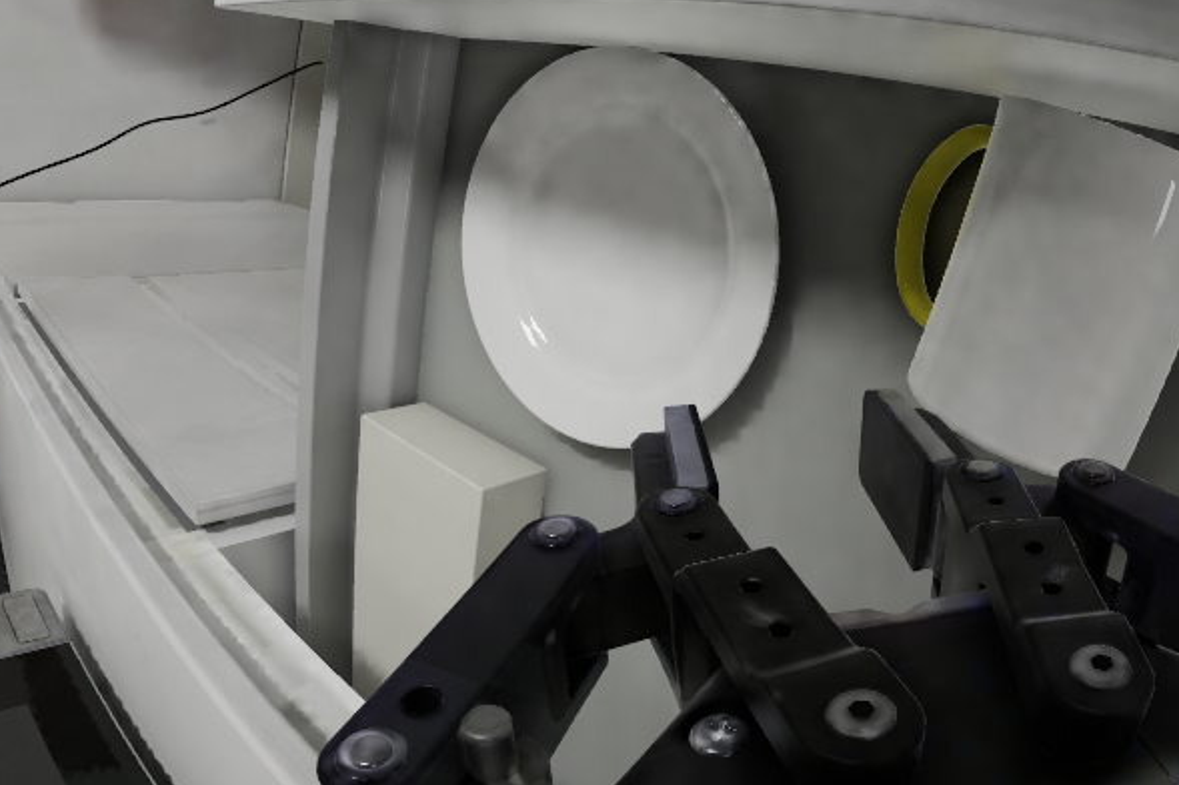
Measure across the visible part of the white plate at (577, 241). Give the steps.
True span ≈ 18.5 cm
Edge pixels: (620, 46), (620, 448)
Apparent span = 448 − 46 = 402 px
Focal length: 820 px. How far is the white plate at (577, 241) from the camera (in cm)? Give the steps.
Depth = focal length × true span ÷ apparent span = 820 × 18.5 ÷ 402 = 37.7 cm
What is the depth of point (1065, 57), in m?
0.168
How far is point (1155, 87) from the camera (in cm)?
16.9
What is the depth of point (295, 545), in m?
0.493
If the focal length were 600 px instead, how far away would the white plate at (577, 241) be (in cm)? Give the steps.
Depth = focal length × true span ÷ apparent span = 600 × 18.5 ÷ 402 = 27.6 cm
